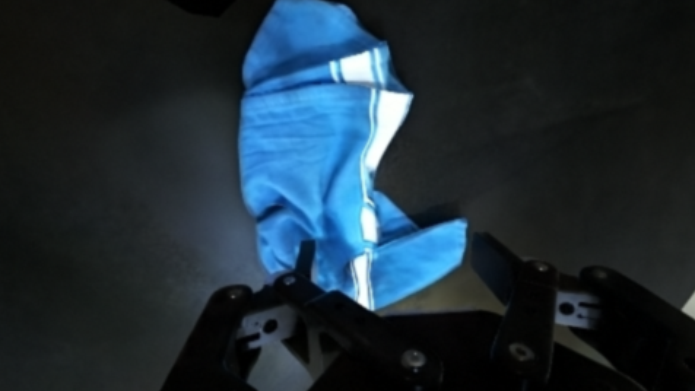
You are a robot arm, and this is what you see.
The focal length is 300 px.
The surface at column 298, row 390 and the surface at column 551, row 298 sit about 16 in from each other.
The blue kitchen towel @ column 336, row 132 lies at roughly 10 in from the camera.
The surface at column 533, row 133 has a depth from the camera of 12 in.
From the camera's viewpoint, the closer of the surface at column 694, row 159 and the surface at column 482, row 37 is the surface at column 482, row 37.
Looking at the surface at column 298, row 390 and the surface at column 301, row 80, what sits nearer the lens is the surface at column 301, row 80.
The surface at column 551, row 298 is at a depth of 3 in.
